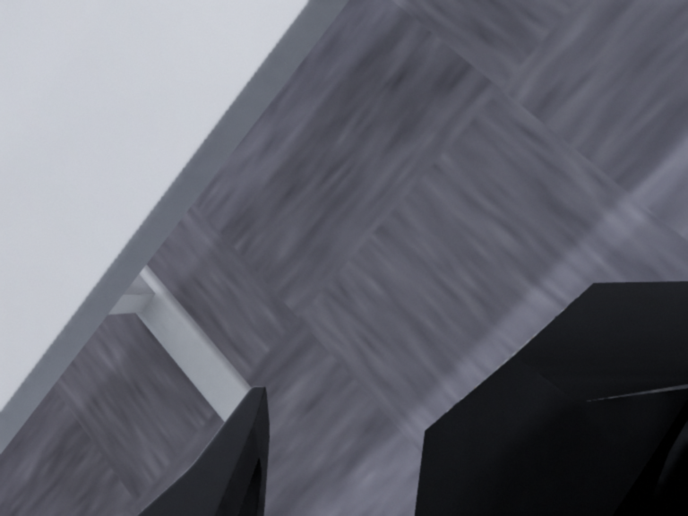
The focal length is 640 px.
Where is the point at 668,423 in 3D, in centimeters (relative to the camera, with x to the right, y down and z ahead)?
(0.9, 0.4, 1.7)

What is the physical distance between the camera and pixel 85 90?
12.12 inches

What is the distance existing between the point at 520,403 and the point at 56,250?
327 mm

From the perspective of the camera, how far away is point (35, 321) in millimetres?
315

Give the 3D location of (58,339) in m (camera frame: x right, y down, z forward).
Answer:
(-0.140, 0.040, 0.313)

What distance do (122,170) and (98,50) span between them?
0.061 m

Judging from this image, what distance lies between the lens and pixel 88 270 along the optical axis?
30.3 cm

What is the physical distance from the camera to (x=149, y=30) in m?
0.294

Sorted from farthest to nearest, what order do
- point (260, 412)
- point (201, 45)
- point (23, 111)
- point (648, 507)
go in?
point (23, 111)
point (201, 45)
point (260, 412)
point (648, 507)

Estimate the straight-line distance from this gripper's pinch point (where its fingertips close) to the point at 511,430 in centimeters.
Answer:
12.4

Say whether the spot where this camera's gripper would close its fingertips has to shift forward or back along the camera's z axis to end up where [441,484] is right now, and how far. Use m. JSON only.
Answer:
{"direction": "back", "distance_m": 0.119}

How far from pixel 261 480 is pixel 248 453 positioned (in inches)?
0.68

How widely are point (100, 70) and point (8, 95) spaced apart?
0.200ft

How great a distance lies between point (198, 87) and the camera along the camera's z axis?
0.928ft

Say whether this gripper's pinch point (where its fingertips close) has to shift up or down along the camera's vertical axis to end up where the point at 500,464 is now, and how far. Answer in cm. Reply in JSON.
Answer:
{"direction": "up", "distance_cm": 2.7}

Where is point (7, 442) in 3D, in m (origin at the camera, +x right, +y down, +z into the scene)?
(-0.185, 0.102, 0.350)

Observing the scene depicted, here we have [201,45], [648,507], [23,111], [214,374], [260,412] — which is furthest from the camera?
[214,374]

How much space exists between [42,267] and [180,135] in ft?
0.329

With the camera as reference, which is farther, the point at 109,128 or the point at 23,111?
the point at 23,111

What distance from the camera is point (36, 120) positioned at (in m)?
0.320

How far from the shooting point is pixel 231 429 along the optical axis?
11.5 cm

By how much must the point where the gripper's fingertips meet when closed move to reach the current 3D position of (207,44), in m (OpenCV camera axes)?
(-0.072, -0.127, 0.143)

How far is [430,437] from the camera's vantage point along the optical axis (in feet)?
0.068

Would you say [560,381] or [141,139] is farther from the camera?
[141,139]

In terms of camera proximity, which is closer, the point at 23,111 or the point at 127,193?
the point at 127,193

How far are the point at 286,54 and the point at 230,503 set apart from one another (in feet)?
0.720

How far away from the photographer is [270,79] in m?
0.283
